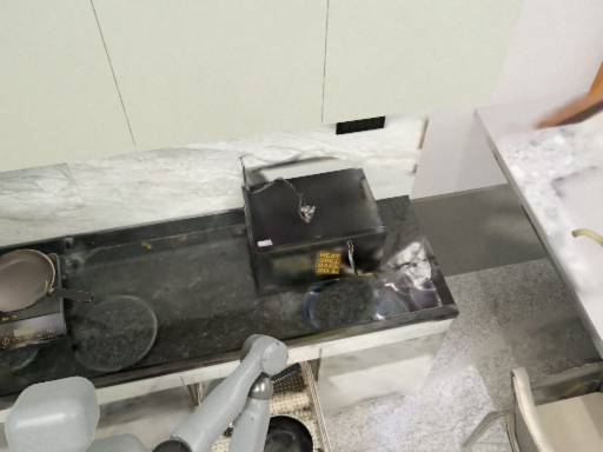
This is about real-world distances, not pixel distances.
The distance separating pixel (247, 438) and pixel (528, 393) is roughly 0.92 meters.
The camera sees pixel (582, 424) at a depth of 2.14 meters.
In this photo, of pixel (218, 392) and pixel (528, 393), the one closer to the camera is pixel (218, 392).
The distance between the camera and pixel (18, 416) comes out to 1.06 meters.
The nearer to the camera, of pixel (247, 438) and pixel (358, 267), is pixel (247, 438).
